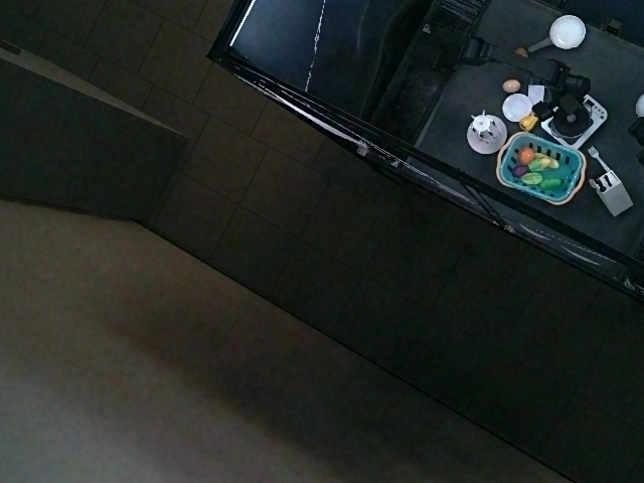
**Using depth, how far is the white pan at column 570, row 30 from the teal basket at column 560, row 171?
1) 0.49 m 2) 1.90 m 3) 1.21 m 4) 0.77 m**
1)

**Less than 2 m from the camera: is that where the teal basket at column 560, row 171 is?
1) No 2) Yes**
1)

**Depth reading at point column 340, row 401?
1) 7.21 m 2) 2.81 m 3) 4.50 m**
2)

**What's the distance to the white pan at column 570, row 30 from the camera position?
1) 1.45 m 2) 2.94 m**
2)

